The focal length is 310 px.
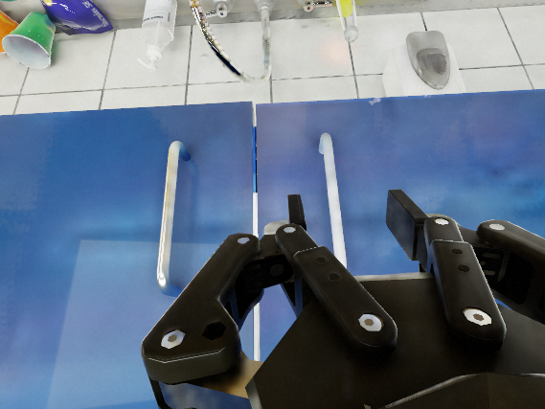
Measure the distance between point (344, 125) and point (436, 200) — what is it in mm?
91

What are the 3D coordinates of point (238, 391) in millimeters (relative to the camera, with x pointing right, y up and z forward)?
(-8, -44, 74)

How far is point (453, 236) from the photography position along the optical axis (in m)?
0.11

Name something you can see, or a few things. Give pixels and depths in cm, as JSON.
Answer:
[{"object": "blue chip bag", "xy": [58, 11], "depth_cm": 72.1}, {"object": "faucet spout", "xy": [200, 18], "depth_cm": 48.8}, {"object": "clear pump bottle", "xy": [152, 34], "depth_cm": 68.5}, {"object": "dispenser", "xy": [425, 56], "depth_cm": 59.7}, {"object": "green cup", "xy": [32, 51], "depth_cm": 79.8}]

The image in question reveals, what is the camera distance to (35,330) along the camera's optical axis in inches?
8.23

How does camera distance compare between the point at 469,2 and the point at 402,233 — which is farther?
the point at 469,2

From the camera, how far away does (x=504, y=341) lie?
0.236 ft

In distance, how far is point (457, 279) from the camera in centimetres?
8.3

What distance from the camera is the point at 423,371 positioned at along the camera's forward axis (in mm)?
67

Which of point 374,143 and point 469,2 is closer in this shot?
point 374,143

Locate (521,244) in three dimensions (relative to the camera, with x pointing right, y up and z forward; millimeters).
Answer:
(86, -14, 104)

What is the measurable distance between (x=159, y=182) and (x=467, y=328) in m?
0.22

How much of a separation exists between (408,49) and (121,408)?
714mm

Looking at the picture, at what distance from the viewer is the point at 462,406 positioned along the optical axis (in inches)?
1.45

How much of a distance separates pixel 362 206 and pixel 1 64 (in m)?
1.02

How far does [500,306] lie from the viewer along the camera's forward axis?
0.08 meters

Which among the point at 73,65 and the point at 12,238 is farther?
the point at 73,65

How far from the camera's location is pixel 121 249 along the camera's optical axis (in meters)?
0.22
